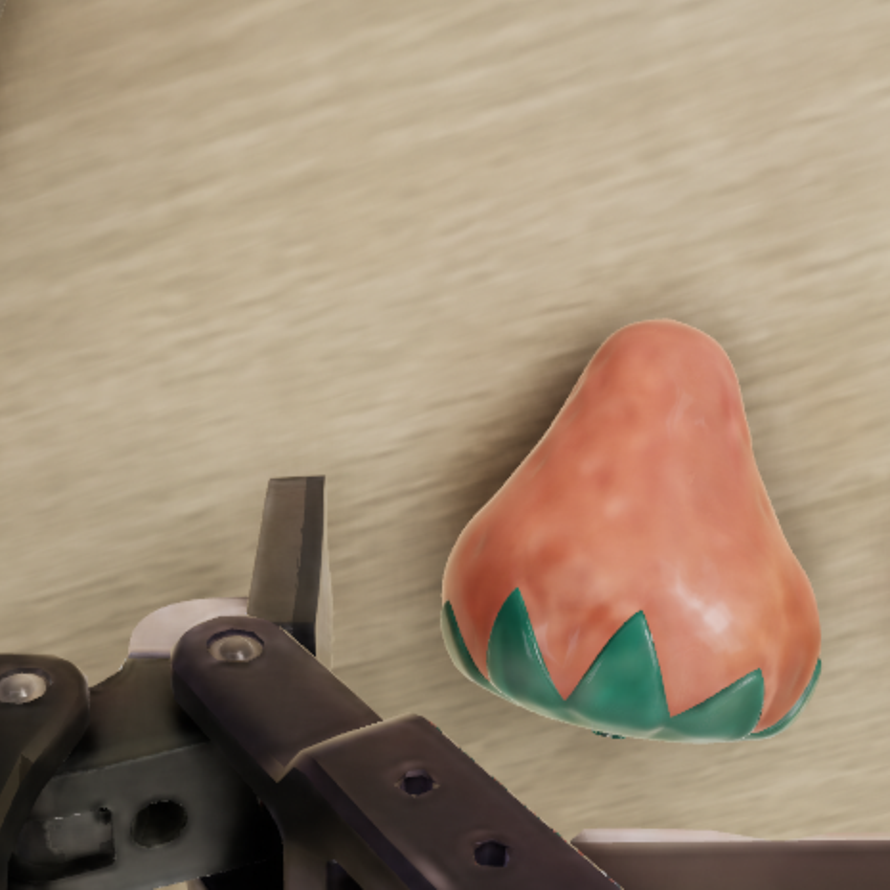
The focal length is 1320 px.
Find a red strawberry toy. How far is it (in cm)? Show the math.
Position in the image: (676, 573)
Endpoints: (440, 622), (771, 505)
Span in pixels = √((771 - 440)² + (622 - 505)²) = 351 px
Actual span ≈ 4.1 cm
Depth = focal length · actual span / span in pixels = 1320 · 4.1 / 351 = 15.4 cm
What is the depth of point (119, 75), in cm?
16.1
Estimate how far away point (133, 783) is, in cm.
11.6
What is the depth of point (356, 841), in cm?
9.2
